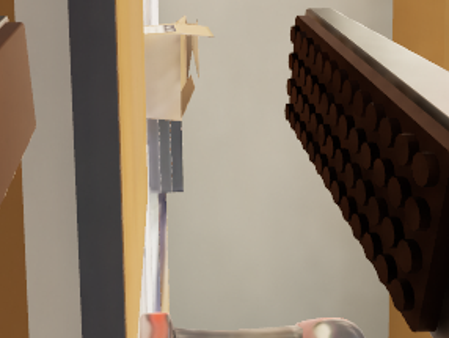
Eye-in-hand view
Query: Right or left: which way to slide the gripper toward point (115, 299)? Reply in plain English.
Result: Left, as far as I can tell.
Query: Distance from the jaw tips to point (115, 299) along the approach axis? Reply in plain English.
Result: Roughly 0.013 m ahead of the tips.
Query: Identify whether point (171, 57) is left or right of the gripper in the image. Reply in plain English.
Result: That's right.
Query: fingertips to point (171, 57), forward component along the gripper's axis only? Reply in plain English.
Result: I'd say 0.411 m.
